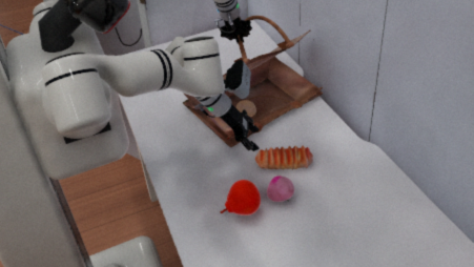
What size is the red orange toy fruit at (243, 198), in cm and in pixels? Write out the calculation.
Actual span ≈ 8.2 cm
Edges: (237, 214), (251, 181)
Apparent span = √((251 − 237)² + (214 − 181)²) = 36 px
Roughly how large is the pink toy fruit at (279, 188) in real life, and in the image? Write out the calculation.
Actual span ≈ 6.5 cm
Edges: (267, 188), (294, 188)
Apparent span = 294 − 267 = 27 px
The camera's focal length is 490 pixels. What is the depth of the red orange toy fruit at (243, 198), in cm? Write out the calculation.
Depth = focal length × actual span ÷ apparent span = 490 × 8.2 ÷ 36 = 111.6 cm
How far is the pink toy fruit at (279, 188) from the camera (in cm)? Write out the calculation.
Depth = focal length × actual span ÷ apparent span = 490 × 6.5 ÷ 27 = 118.0 cm
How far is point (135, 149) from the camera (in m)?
2.397
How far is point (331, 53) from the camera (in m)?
1.433
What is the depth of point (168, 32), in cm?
188.2
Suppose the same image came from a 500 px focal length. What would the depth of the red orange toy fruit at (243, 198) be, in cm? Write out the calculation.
Depth = focal length × actual span ÷ apparent span = 500 × 8.2 ÷ 36 = 113.9 cm
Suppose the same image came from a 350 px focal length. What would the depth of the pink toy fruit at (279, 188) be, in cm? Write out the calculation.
Depth = focal length × actual span ÷ apparent span = 350 × 6.5 ÷ 27 = 84.3 cm
